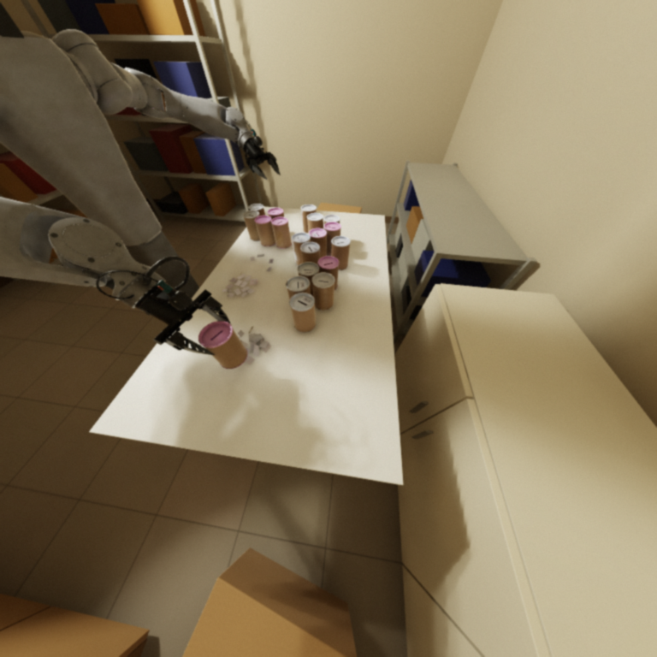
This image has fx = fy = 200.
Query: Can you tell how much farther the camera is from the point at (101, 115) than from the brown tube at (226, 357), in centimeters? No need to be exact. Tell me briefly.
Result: Approximately 7cm.
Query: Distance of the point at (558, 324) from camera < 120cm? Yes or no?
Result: Yes
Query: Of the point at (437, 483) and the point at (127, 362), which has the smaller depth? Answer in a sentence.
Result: It's the point at (437, 483).
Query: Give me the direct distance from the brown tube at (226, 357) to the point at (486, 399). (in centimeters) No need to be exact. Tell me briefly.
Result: Around 67cm.
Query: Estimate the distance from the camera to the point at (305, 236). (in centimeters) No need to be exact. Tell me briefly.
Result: Around 78cm.
